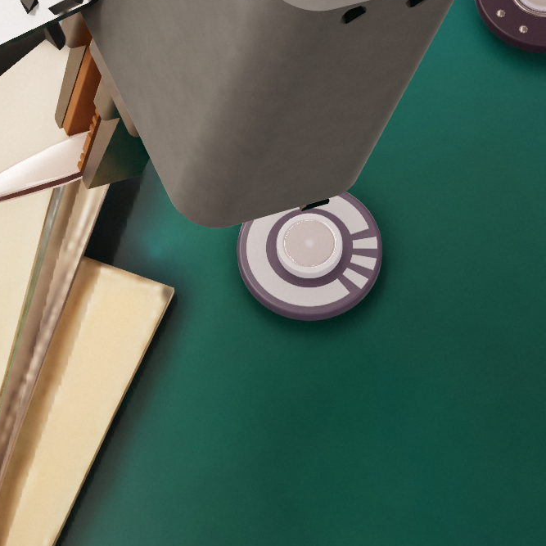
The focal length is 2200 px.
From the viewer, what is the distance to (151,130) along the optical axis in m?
0.476

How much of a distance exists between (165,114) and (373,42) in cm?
5.8

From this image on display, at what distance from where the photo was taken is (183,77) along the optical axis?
45.2 centimetres

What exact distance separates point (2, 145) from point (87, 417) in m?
0.082

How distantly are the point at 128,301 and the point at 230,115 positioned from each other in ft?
0.651

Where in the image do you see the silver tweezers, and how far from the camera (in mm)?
(54, 157), 571 mm

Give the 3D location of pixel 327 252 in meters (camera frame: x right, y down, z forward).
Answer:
(0.016, -0.006, 0.631)

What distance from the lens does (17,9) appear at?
0.483 metres

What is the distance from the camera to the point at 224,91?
0.437 m

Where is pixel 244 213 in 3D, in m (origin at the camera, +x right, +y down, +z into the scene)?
(-0.006, -0.013, 0.474)

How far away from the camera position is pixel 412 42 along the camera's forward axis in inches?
17.16

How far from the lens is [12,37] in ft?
1.576

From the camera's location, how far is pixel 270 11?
411 millimetres

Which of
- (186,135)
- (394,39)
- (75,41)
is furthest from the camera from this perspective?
(75,41)

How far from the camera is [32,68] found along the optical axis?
0.638 m

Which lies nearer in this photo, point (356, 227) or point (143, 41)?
point (143, 41)

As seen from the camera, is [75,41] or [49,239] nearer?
[75,41]

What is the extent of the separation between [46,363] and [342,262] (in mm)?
90
